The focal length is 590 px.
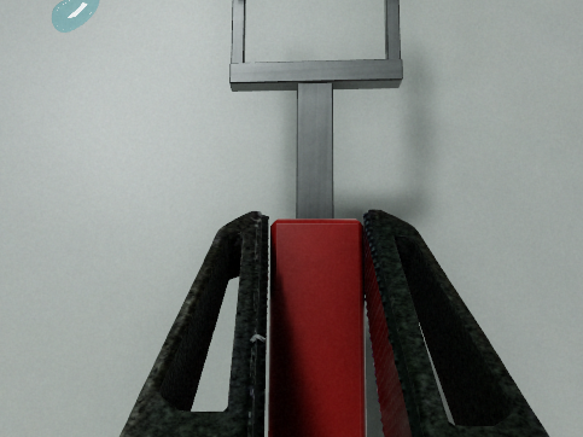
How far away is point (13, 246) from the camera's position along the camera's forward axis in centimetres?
17.4

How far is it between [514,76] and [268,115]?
2.89 inches

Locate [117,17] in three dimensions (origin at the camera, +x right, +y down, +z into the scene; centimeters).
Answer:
(-5.7, -6.5, 18.9)

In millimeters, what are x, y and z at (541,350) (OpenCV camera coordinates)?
(67, 36, 166)

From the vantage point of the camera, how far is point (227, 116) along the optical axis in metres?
0.181

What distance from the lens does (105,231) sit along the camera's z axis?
0.174 m

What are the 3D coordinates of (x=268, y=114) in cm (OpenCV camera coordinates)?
(-0.7, -3.2, 18.1)

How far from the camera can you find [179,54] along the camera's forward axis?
0.608 ft

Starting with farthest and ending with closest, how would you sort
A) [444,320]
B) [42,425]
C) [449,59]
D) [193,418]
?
1. [449,59]
2. [42,425]
3. [444,320]
4. [193,418]

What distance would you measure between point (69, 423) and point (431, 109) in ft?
0.460

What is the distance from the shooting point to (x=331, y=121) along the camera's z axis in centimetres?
13.0

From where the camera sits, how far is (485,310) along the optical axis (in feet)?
0.551

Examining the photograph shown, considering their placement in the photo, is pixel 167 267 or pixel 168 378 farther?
pixel 167 267

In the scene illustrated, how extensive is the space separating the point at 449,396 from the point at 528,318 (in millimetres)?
81

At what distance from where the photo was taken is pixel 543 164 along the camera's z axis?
176 mm

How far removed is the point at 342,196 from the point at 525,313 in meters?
0.060

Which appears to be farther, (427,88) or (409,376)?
(427,88)

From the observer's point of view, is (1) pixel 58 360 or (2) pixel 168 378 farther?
(1) pixel 58 360

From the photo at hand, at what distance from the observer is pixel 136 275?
171mm

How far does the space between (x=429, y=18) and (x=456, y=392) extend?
5.07 inches

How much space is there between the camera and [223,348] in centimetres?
16.7

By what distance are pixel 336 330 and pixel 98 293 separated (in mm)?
89

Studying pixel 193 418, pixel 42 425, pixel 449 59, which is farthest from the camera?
pixel 449 59
